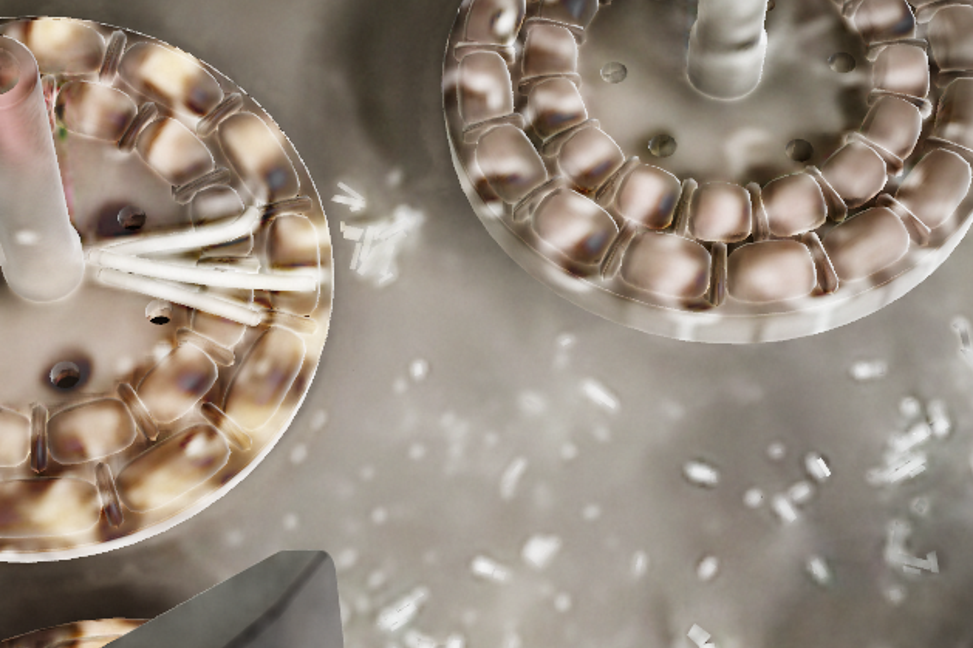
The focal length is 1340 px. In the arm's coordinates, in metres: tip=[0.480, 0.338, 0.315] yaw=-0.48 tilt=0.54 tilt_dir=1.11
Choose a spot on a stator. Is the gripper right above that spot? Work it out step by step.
Stator: at (645, 144)
Where the gripper would land: (721, 620)
Gap right in the image ~ -0.016 m
Gap up in the image ~ 0.110 m
Image right, in the arm's axes = (cos(yaw), sin(yaw)) = (cos(-0.48), sin(-0.48)) = (0.887, -0.462)
Image up, in the arm's axes = (-sin(yaw), cos(yaw)) = (0.462, 0.887)
Move = gap right * image right + gap up * image up = -0.016 * (0.887, -0.462) + 0.110 * (0.462, 0.887) = (0.037, 0.105) m
Target = tip + move = (0.480, 0.338) + (0.037, 0.105) = (0.517, 0.443) m
Length of the move = sqrt(0.037**2 + 0.105**2) = 0.111 m
Lined up (within 0.02 m)? 0.111 >= 0.02, so no
